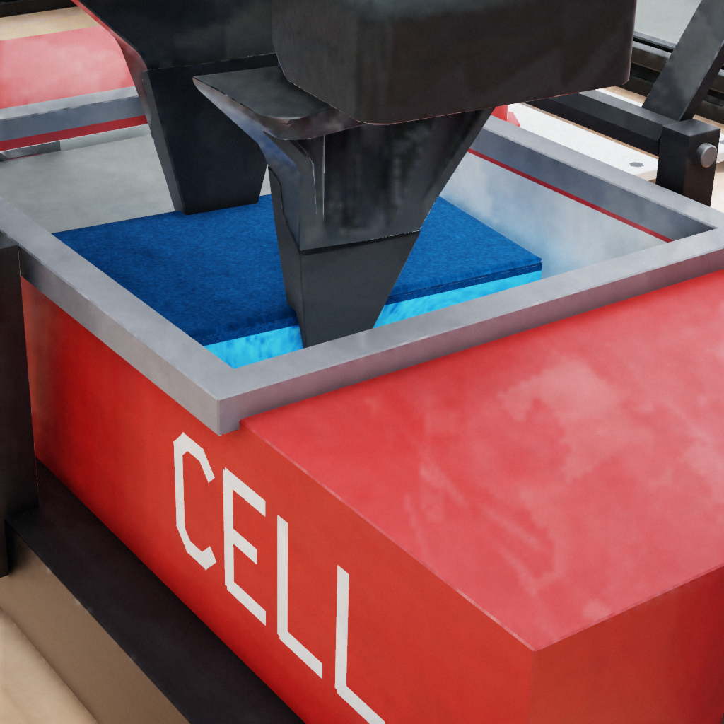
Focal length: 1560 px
* **camera-to-spot at pixel <182, 197> distance:** 366mm.
* **camera-to-spot at pixel <170, 664> distance:** 275mm.
* **camera-to-spot at pixel <510, 520> distance:** 230mm.
* **camera-to-spot at pixel <261, 23> distance:** 363mm.
* **camera-to-spot at pixel <10, 575> distance:** 321mm.
* **camera-to-spot at pixel <403, 293> distance:** 336mm.
* **lens-to-spot at pixel <368, 317> distance:** 330mm.
* **dist the spot at pixel <403, 293> to the spot at pixel <368, 317>:** 11mm.
